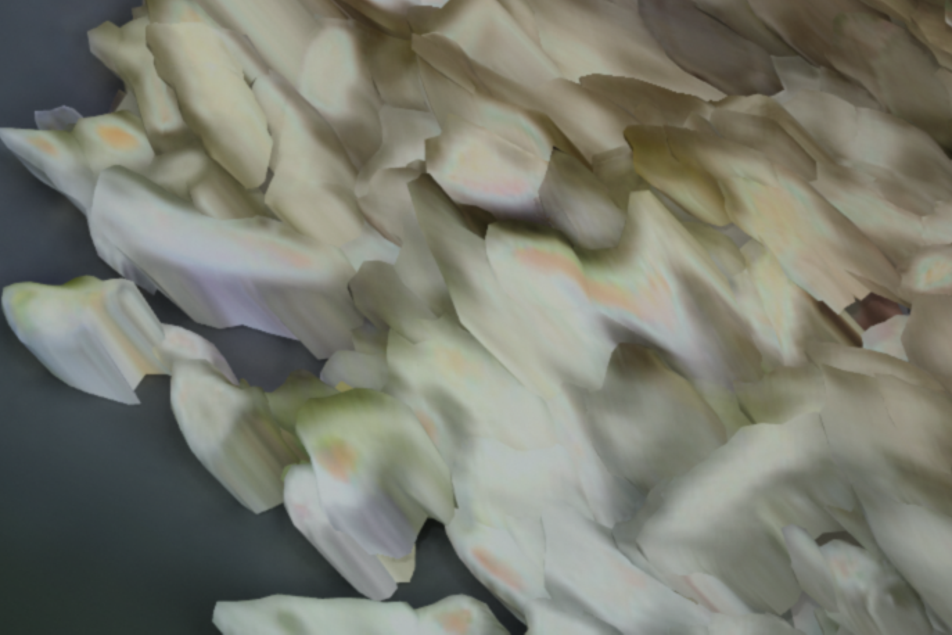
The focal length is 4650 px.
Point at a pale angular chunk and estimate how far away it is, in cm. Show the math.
Location: (100, 336)
Edges: (27, 348), (164, 334)
Size in pixels = sqrt((164 - 27)^2 + (348 - 334)^2) = 138 px
Actual size ≈ 2.8 cm
Distance from the camera = focal length * actual size / size in pixels = 4650 * 2.8 / 138 = 94.3 cm
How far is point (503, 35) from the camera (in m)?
0.99
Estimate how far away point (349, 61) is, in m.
1.00
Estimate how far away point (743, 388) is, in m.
0.93
